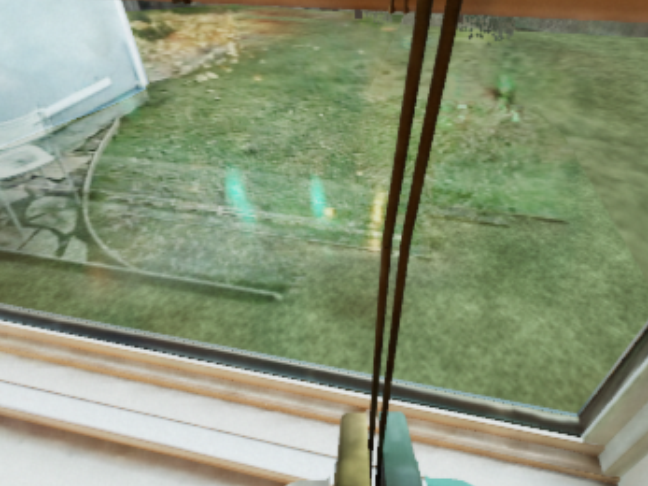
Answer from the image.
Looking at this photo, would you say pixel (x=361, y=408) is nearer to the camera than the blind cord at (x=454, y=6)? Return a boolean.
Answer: false
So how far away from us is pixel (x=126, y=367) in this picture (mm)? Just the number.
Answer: 390
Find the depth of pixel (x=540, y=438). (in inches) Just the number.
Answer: 12.0
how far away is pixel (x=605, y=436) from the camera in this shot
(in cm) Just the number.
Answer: 28.2
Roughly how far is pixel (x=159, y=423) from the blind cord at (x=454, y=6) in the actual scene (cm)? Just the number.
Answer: 40.0
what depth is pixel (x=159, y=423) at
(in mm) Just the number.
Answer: 361
